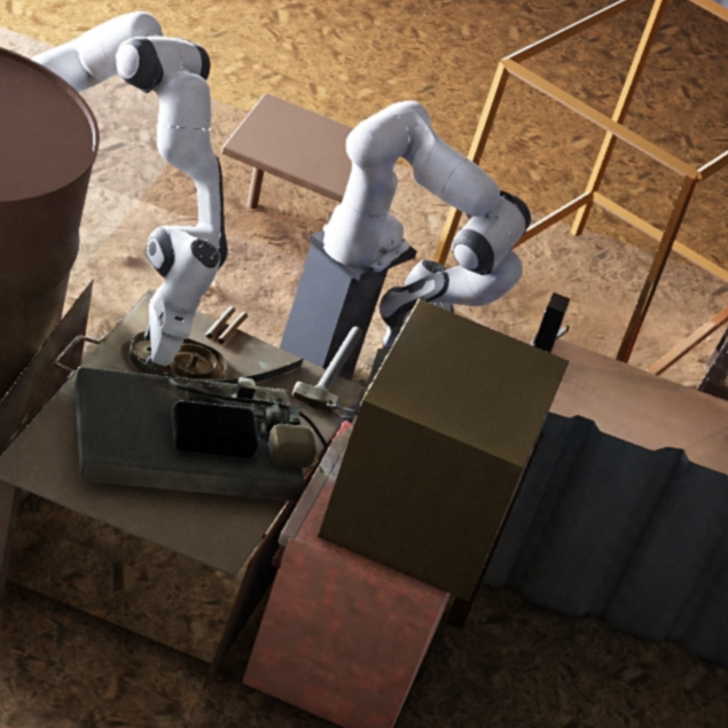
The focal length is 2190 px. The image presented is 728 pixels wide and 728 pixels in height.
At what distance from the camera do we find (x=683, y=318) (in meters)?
5.959

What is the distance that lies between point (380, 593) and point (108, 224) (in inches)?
72.03

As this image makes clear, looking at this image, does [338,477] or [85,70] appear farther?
[85,70]

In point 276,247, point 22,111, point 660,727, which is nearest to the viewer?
point 22,111

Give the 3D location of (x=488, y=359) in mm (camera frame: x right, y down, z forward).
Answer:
(242, -9, 4245)

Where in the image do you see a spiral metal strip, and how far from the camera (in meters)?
[186,344], 4.761 meters

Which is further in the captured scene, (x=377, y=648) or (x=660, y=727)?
(x=660, y=727)

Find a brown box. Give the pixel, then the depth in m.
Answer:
(416,444), 4.066 m

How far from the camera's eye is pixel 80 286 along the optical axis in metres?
5.525

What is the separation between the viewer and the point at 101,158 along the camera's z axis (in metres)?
6.005

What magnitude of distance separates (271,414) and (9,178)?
28.73 inches

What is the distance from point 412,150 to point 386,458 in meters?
1.121

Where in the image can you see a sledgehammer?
[312, 396]

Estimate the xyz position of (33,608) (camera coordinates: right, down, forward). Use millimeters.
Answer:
(-695, 514, 4613)

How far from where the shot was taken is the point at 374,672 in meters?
4.423

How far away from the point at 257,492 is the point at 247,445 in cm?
9.8

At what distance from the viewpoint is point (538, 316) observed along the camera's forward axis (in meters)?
5.839

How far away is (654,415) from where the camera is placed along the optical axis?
4.921m

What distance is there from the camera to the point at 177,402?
4442mm

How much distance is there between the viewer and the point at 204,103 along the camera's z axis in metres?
4.570
